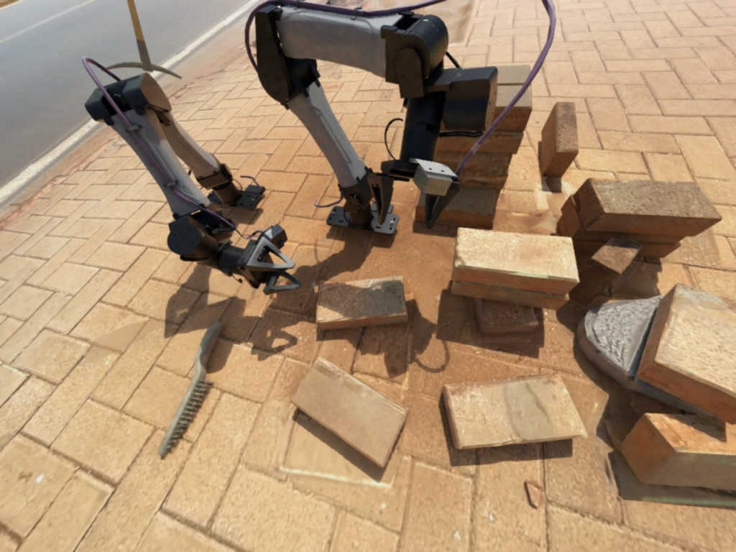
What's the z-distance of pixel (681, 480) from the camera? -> 365 millimetres
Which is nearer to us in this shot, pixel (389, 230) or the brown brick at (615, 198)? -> the brown brick at (615, 198)
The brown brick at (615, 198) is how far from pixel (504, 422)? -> 462 millimetres
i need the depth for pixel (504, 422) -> 421 millimetres
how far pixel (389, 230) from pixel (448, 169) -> 318 millimetres
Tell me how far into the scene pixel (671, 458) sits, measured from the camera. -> 341 millimetres
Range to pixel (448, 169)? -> 377 millimetres
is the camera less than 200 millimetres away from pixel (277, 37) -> no
